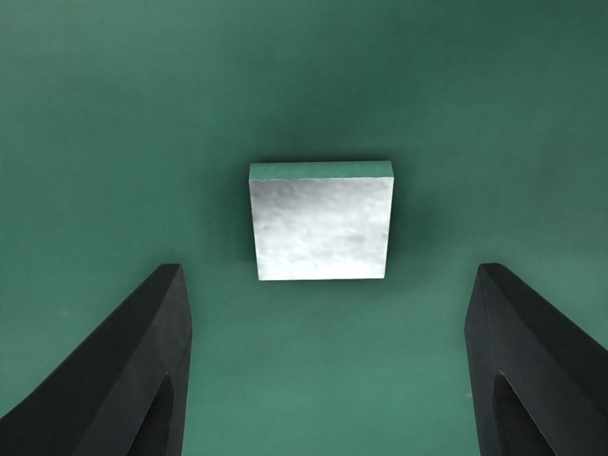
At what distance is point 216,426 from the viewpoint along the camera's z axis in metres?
0.133

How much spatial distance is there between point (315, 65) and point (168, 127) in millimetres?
22

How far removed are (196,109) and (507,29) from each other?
4.0 cm

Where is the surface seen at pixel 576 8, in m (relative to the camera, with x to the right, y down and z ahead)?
(0.032, -0.026, 0.073)

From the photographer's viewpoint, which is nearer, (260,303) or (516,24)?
(516,24)

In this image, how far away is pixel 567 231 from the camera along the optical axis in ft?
0.316

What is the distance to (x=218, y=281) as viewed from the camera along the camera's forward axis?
10.3 centimetres

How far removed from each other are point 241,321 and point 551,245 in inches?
2.12

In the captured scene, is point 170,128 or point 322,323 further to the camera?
point 322,323

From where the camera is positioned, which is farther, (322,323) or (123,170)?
(322,323)

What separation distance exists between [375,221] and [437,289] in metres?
0.023

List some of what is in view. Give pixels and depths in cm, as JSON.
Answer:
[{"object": "silver square block", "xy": [290, 231], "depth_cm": 9.0}]

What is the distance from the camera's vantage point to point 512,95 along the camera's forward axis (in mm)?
80

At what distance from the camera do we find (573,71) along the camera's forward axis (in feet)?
0.257

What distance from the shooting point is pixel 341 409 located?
0.129 m

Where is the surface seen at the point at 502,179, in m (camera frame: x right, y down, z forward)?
(0.029, -0.007, 0.089)

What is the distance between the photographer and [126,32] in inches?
2.93

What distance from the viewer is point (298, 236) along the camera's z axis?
0.090m
